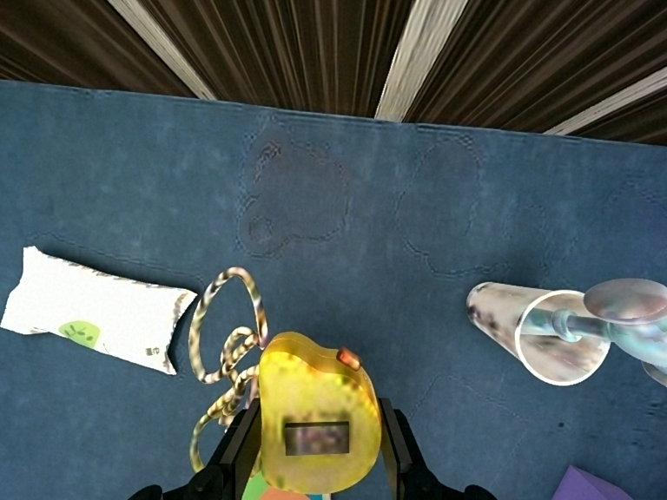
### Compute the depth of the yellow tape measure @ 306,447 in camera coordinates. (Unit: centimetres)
around 9.8 cm

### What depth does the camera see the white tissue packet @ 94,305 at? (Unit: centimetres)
around 20.8 cm

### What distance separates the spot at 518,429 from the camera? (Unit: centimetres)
around 24.1 cm

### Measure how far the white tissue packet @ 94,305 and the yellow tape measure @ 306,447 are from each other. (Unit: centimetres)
around 27.1 cm

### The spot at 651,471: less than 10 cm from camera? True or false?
false

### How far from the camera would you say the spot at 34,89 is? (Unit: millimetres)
around 234 mm

